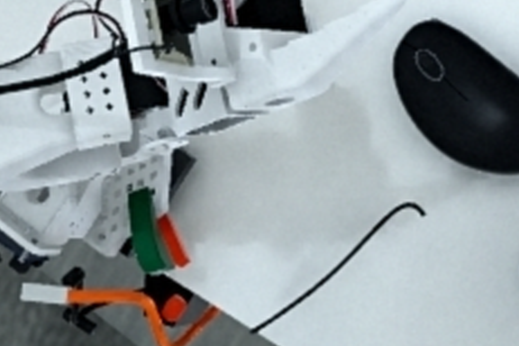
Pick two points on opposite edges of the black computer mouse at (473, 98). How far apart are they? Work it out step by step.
Physical size: about 6.7 cm
Opposite edges: (435, 147), (502, 63)
Apparent size = sqrt((502 - 435)^2 + (147 - 63)^2) = 107 px
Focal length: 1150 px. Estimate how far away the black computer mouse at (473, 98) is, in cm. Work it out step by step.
Distance = focal length * physical size / apparent size = 1150 * 6.7 / 107 = 72.0 cm
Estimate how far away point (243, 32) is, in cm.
52.6
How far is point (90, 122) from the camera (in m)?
0.579
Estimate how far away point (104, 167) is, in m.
0.638
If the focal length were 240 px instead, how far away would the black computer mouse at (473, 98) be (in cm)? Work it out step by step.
Distance = focal length * physical size / apparent size = 240 * 6.7 / 107 = 15.0 cm
